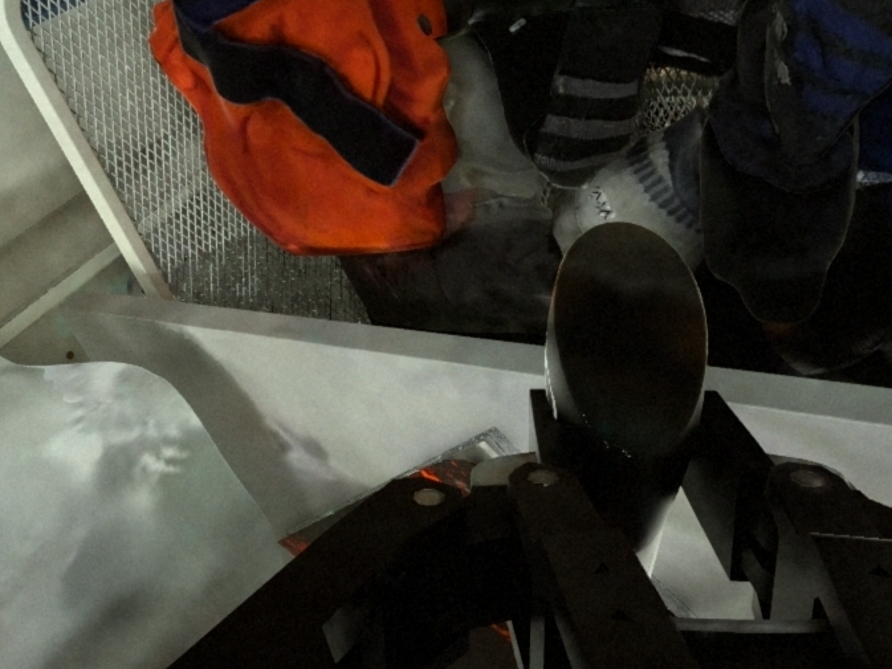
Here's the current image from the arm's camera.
How distant is the orange cloth at (282,72) from the gripper fingertips (centimeters)?

27.3 centimeters

Seen from my wrist camera, is the black sock at (525,29) above or below my line, and how far (centimeters)?

up 9.3 centimeters

Where along the depth axis is the striped sock at (597,27), counting from the camera (centimeters)?

33.2 centimeters

how much further does the gripper need to advance to be level with the black sock at (525,29)
Measure in centimeters.

21.4 centimeters

